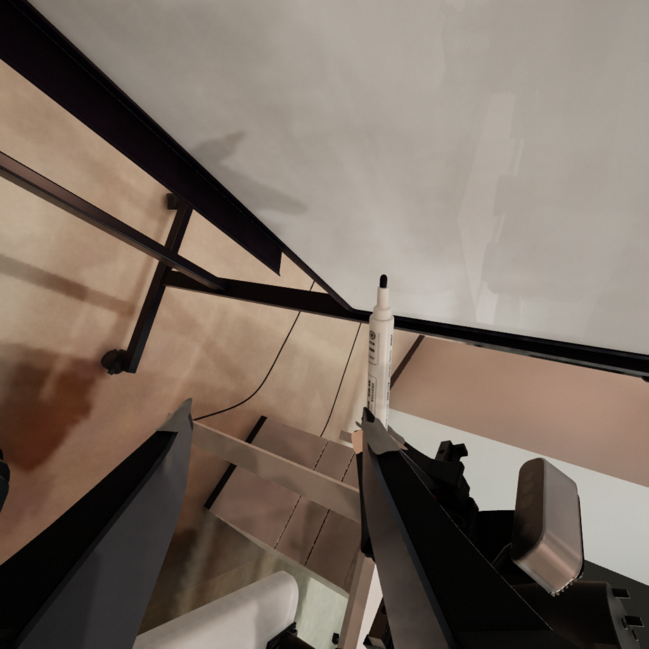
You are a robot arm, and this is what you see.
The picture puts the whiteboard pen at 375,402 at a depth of 231 mm.
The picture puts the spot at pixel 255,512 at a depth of 1228 mm.
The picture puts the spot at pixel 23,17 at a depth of 205 mm.
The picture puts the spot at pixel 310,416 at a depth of 1892 mm.
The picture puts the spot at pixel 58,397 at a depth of 839 mm.
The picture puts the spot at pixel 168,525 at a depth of 90 mm.
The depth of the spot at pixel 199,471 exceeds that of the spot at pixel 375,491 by 1179 mm.
